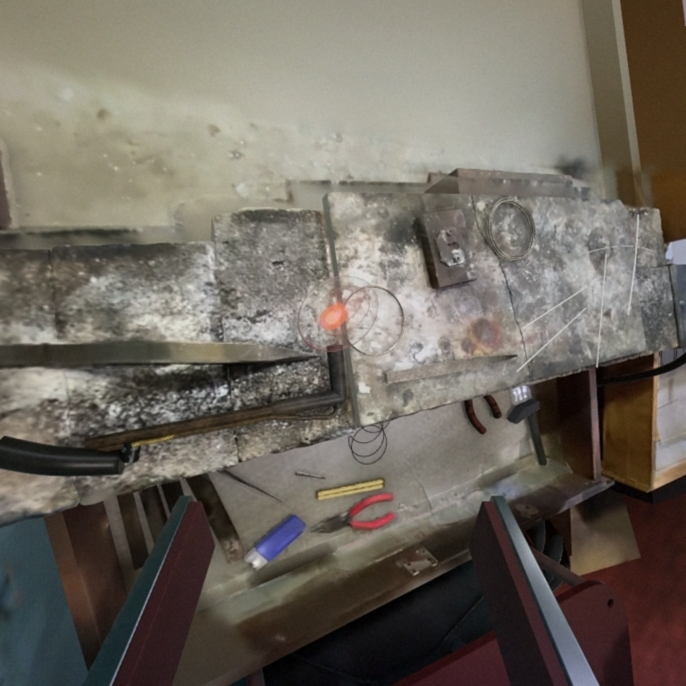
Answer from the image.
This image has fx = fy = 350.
How far is the red handled pliers at (338, 524) from me, looking through this camera?
51.7 centimeters.
Point (328, 248) to the red handled pliers at (338, 524), how far?
40.9 centimeters.
I'd like to know which is nearer the camera: the dark flat bar at (129, 526) or the pointed metal bar at (195, 352).
The pointed metal bar.
